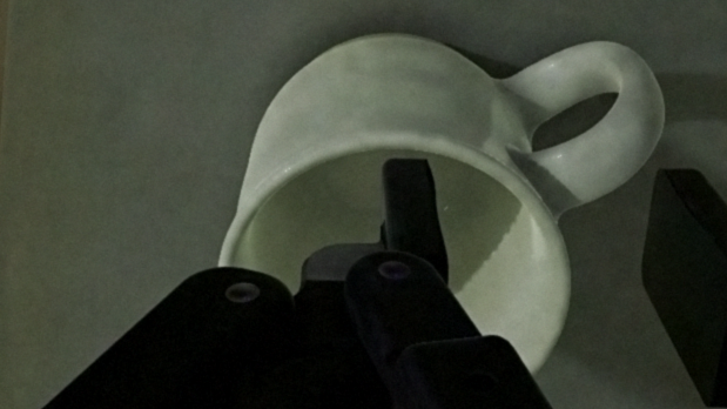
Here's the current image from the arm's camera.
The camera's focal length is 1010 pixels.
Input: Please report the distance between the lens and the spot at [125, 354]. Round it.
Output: 11 cm
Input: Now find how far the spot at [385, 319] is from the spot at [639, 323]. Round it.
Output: 28 cm
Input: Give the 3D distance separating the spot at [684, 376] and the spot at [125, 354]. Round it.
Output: 32 cm
